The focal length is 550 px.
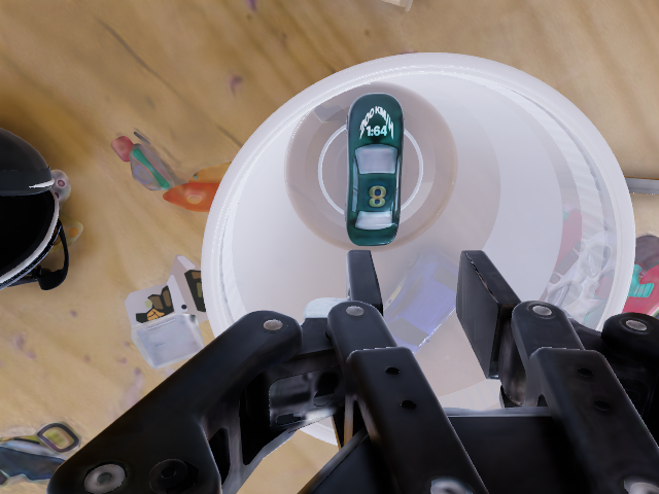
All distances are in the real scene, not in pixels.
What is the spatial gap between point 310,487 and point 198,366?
0.033 m

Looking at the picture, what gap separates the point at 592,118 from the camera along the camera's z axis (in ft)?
0.896

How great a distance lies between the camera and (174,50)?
25.7 cm

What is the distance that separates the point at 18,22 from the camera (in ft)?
0.823

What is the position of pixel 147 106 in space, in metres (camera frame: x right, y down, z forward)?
(-0.087, -0.067, 0.265)

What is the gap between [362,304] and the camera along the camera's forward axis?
4.97 inches

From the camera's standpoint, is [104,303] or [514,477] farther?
[104,303]

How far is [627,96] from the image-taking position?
0.270 meters

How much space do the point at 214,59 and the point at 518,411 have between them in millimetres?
217

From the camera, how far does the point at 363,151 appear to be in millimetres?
258

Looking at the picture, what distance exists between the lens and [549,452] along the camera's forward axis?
0.285 feet

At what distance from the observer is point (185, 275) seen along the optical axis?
29.6 cm

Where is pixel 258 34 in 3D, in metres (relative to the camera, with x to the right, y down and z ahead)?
(-0.032, -0.098, 0.255)

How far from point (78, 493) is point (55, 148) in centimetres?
23.5

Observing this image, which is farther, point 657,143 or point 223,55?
point 657,143

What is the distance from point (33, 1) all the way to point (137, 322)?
0.164 meters

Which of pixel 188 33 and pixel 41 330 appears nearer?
pixel 188 33
